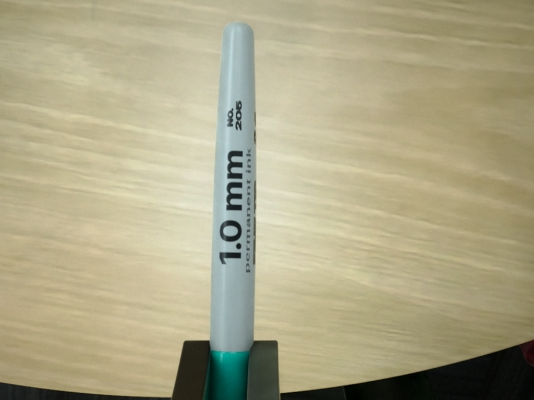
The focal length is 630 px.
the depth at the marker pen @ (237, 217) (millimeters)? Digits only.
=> 158
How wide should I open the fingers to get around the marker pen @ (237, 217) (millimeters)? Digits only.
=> 11
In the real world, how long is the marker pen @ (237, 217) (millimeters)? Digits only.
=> 84
